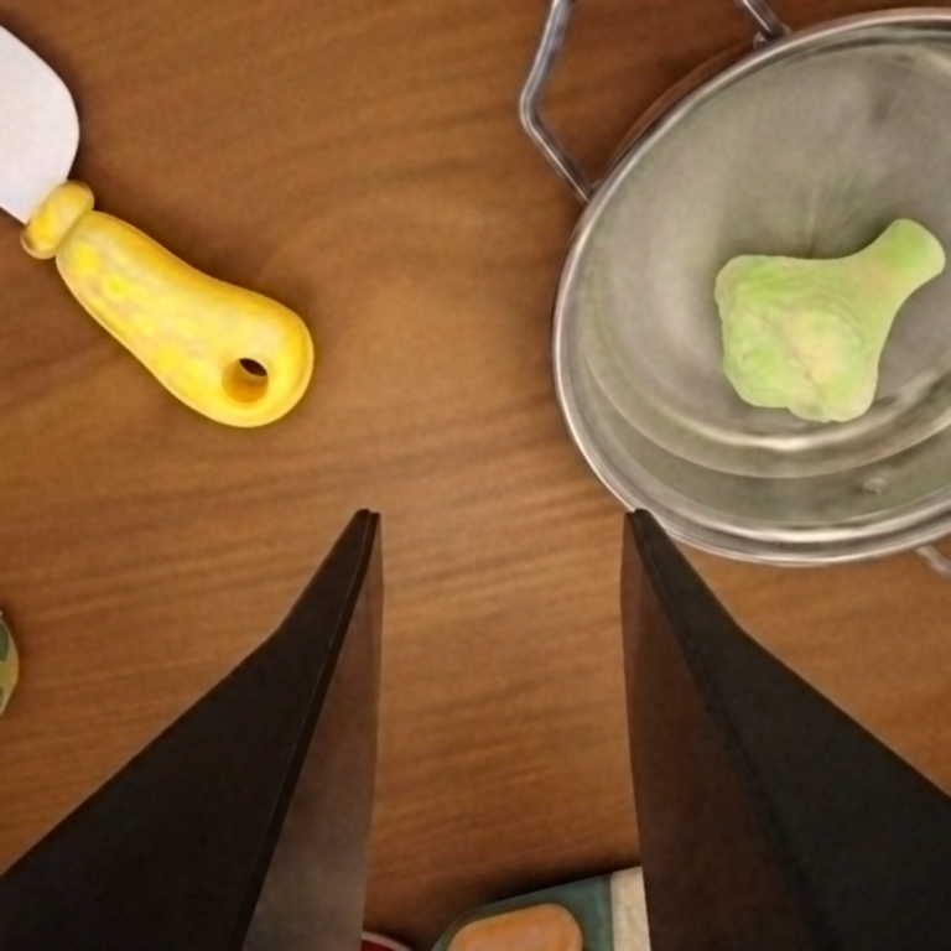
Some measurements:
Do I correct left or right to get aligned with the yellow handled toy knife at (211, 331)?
Left.
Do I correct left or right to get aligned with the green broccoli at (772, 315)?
Right.
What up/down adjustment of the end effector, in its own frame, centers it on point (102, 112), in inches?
Up by 1.8 in.
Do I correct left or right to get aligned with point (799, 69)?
Right.
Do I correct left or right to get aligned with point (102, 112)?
Left.
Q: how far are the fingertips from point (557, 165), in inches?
2.7 in.
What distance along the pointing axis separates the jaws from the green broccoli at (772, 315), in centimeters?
5.8 cm.
